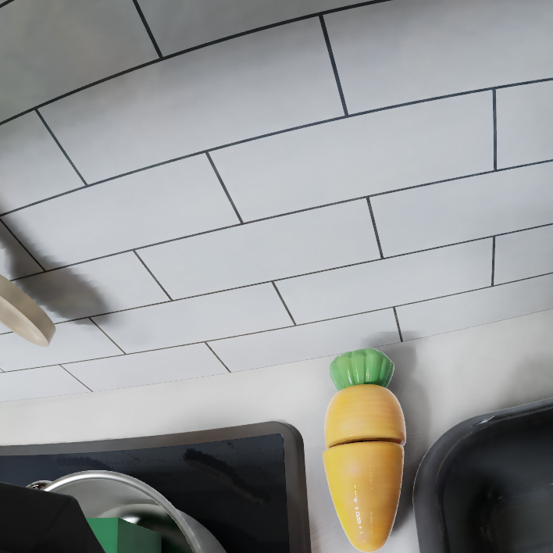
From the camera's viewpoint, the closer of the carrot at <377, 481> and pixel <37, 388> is the carrot at <377, 481>.
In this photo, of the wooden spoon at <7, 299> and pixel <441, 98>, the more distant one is the wooden spoon at <7, 299>.
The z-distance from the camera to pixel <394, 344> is 26.7 centimeters.
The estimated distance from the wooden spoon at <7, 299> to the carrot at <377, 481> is 16.9 centimeters.
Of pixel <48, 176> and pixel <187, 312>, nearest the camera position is pixel <48, 176>.
